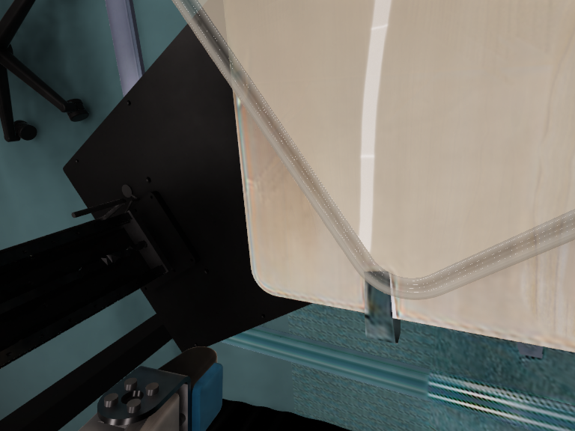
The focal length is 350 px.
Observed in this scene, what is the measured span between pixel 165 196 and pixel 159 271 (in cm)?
15.0

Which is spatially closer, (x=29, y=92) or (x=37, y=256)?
(x=37, y=256)

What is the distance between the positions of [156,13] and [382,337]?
1.130m

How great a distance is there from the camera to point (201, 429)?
135 millimetres

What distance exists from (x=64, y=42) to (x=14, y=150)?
1.918 ft

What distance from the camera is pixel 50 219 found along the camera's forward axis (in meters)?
1.610

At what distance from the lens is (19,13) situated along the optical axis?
1.168 metres

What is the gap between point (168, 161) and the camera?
0.702m

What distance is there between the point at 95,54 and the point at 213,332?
0.998 metres

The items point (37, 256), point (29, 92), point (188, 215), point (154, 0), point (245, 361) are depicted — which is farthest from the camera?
point (29, 92)

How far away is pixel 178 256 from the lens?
74.7 centimetres

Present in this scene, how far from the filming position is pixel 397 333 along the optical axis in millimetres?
287

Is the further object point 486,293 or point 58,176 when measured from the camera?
point 58,176

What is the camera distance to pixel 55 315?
58.2 centimetres

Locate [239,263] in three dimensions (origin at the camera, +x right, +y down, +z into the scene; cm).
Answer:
(-9.0, 9.4, 69.8)

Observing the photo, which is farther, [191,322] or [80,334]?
[80,334]

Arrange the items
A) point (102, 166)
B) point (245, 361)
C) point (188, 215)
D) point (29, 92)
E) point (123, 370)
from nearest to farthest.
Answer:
point (188, 215)
point (102, 166)
point (123, 370)
point (245, 361)
point (29, 92)

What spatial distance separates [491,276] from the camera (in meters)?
0.226

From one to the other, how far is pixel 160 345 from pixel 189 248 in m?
0.729

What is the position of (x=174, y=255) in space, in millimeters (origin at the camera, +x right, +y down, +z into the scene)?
(-230, 83, 752)

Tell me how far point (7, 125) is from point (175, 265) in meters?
1.085

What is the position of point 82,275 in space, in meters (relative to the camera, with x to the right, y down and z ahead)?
(-0.331, 0.098, 0.610)

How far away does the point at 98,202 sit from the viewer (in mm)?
834
